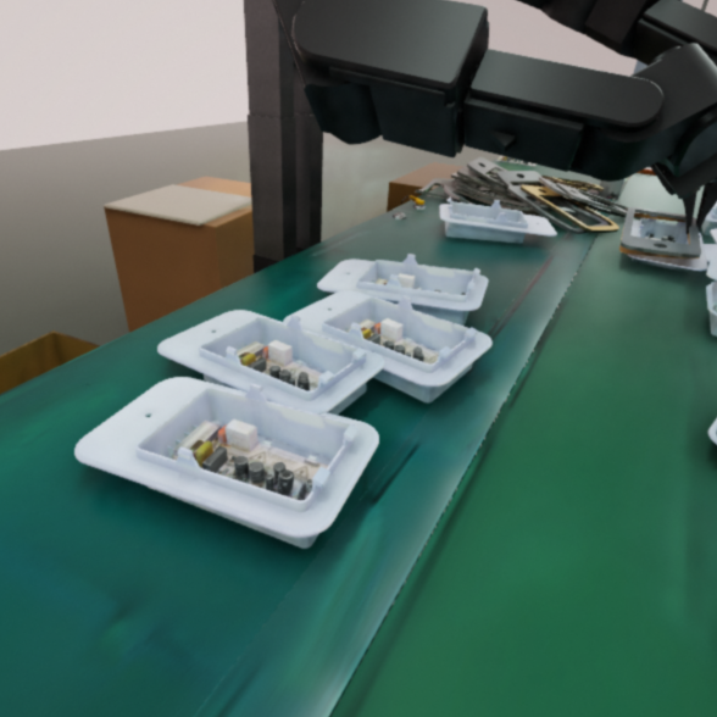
1. distance camera the plastic housing at 442,357
(Unit: inches) Round it.
16
2. Which is further into the scene, the white housing at 456,224 or the flat sheet at 187,209?
flat sheet
3. Give the depth of the surface at 333,343 relative to the camera. (Unit: inches) Round it.
17
4. depth check: the surface at 143,504 beyond the surface at 374,621?
yes
5. Which one is more in the foreground, the surface at 561,250 or the surface at 261,673?
surface at 261,673
6. How much farther from the camera is the surface at 484,272 than the surface at 323,481, in inches? Round it.
16
